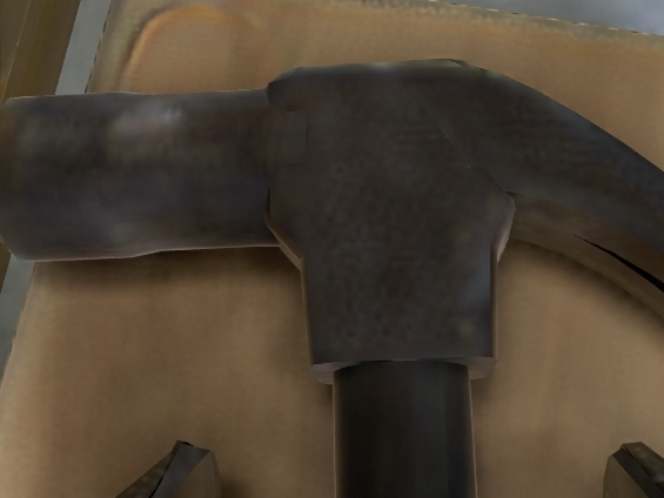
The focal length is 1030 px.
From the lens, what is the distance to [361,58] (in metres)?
0.184

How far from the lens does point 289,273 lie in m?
0.174

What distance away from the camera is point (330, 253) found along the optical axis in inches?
5.82

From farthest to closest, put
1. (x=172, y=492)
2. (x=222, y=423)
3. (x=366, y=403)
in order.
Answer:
(x=222, y=423) > (x=366, y=403) > (x=172, y=492)

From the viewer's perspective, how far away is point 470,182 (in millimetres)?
148

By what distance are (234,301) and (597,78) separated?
7.4 centimetres

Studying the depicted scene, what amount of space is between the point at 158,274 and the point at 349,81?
0.159ft

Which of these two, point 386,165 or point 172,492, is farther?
point 386,165

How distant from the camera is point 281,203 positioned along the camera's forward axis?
0.150m

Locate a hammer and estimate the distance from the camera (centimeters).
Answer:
(387, 258), 14.7 centimeters

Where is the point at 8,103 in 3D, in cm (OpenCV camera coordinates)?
(-5.0, -2.2, 16.2)

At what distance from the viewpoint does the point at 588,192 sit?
0.475 feet

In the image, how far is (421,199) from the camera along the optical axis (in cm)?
14.8

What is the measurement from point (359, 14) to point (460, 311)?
0.222 ft

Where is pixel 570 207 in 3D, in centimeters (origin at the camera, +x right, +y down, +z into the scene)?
(3.4, -0.6, 14.6)

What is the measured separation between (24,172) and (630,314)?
0.320 ft

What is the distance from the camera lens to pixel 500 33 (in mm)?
183

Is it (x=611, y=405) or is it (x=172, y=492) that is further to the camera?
(x=611, y=405)
